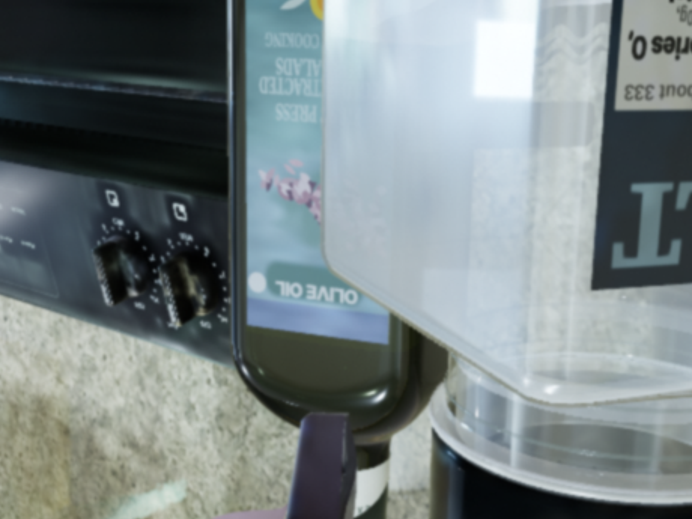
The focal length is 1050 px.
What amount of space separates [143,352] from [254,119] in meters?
0.615

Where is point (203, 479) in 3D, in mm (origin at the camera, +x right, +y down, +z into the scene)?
(-122, 188, 909)

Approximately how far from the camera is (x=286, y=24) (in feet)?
1.112

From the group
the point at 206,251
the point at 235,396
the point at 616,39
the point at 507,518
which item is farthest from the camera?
the point at 235,396

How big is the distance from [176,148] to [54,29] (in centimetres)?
14.6

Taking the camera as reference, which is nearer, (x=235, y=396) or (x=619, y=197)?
(x=619, y=197)

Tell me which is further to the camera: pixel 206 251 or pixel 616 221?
pixel 206 251

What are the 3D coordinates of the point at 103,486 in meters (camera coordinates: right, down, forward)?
(-0.230, 0.216, 1.009)

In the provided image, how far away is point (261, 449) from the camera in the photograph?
2.804ft

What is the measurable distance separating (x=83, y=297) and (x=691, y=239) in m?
0.774

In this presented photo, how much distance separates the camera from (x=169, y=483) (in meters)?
0.941

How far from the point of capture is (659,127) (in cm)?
10.8

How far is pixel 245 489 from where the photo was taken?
0.875m

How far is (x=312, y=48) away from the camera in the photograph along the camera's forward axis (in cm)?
33.7

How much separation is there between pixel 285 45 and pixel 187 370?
59.3 centimetres

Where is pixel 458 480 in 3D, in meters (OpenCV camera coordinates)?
(0.016, 0.032, 0.151)

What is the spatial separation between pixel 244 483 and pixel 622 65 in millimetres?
804

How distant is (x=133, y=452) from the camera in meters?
0.969

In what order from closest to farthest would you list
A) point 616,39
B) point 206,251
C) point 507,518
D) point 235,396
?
point 616,39
point 507,518
point 206,251
point 235,396

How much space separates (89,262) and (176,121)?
5.56 inches

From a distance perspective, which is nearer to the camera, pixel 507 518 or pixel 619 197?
pixel 619 197

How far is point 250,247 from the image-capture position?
0.361 m

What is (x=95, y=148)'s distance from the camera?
79.5cm
